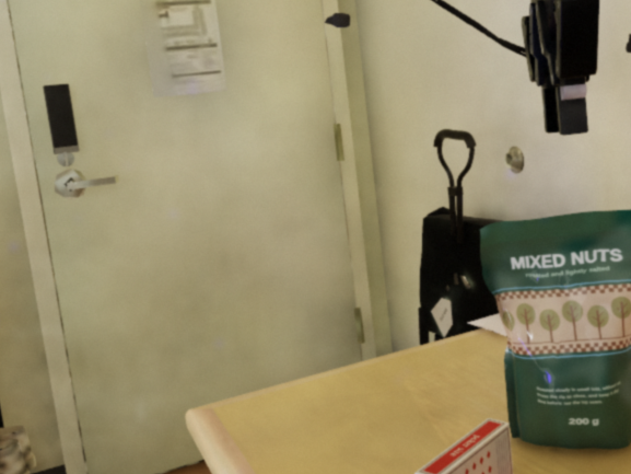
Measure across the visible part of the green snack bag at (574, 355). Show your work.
Physical span ~ 19.4 cm
Opposite edges: (567, 214), (580, 448)
Span in the image = sqrt((580 - 567)**2 + (448 - 214)**2) = 234 px
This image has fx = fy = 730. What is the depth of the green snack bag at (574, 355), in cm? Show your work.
Distance = focal length * physical span / span in the image = 730 * 19.4 / 234 = 60.5 cm
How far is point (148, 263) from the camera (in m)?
2.186
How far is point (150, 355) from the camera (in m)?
2.209
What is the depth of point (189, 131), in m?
2.210
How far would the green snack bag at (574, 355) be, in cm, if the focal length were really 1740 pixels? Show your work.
Distance = focal length * physical span / span in the image = 1740 * 19.4 / 234 = 144.3 cm
